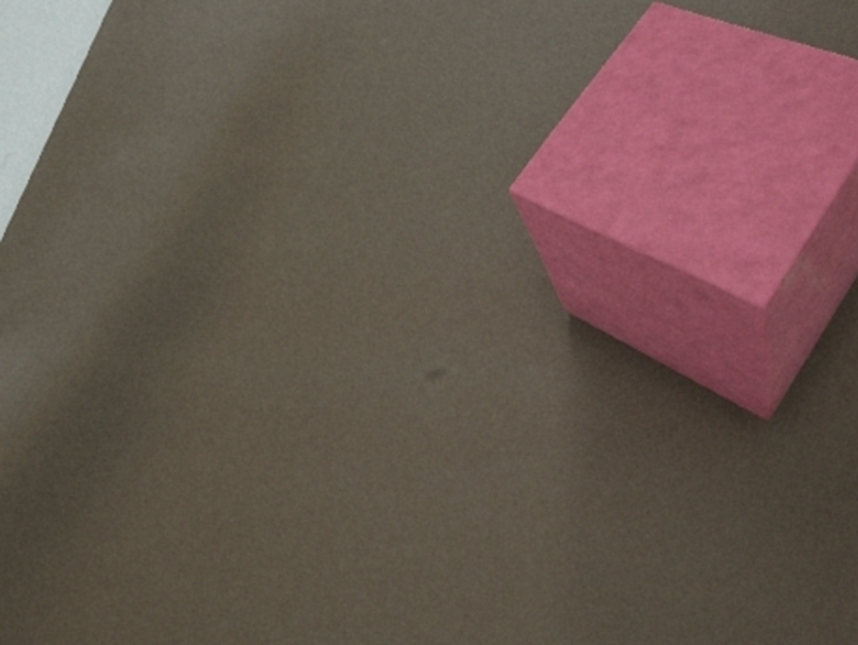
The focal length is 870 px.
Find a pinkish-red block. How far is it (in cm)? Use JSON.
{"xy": [754, 237], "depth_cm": 17.1}
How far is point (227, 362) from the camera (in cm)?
27.3
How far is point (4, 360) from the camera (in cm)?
29.4
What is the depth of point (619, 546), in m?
0.210
